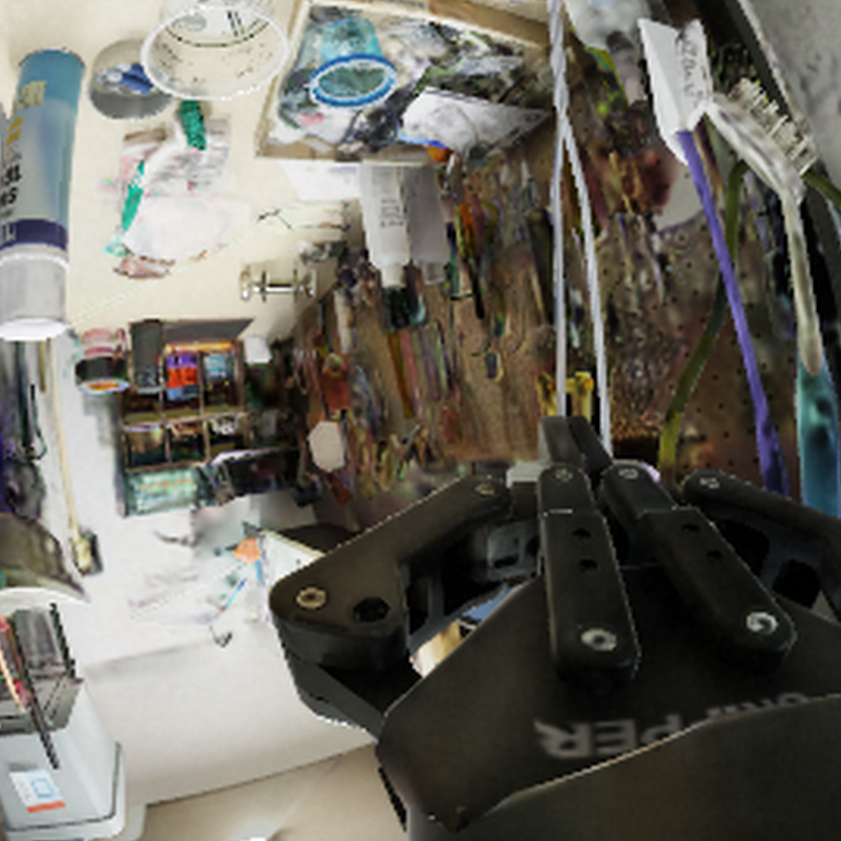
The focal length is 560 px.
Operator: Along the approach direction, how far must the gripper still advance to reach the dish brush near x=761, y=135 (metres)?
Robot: Estimated 0.104 m.
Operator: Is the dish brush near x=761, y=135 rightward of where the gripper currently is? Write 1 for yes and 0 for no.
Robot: 1
